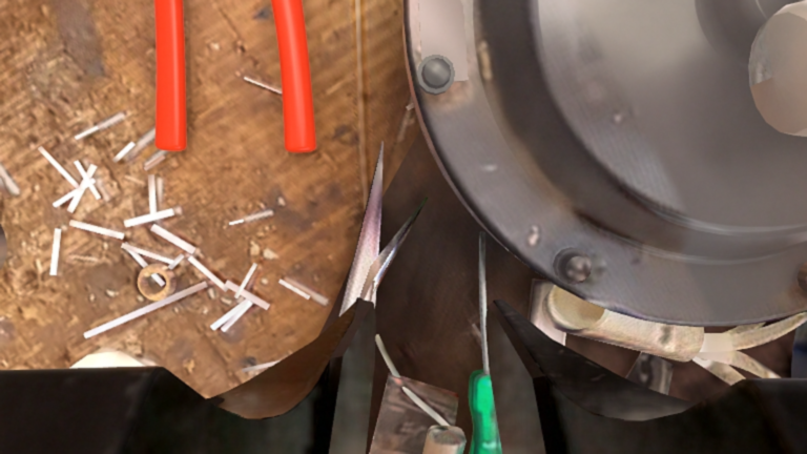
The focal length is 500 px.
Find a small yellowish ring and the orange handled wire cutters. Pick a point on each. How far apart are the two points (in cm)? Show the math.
Small yellowish ring: at (167, 292), depth ≈ 19.0 cm
Orange handled wire cutters: at (294, 97), depth ≈ 18.2 cm
Offset across the image ≈ 8.8 cm
Depth offset = 19.0 − 18.2 = 0.8 cm
Straight-line distance = √(offset across the image² + depth offset²) = √(8.8² + 0.8²) = 8.8 cm
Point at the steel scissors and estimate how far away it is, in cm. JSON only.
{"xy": [359, 285], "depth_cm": 18.9}
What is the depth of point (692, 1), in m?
0.12
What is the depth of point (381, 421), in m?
0.19
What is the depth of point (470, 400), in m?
0.19
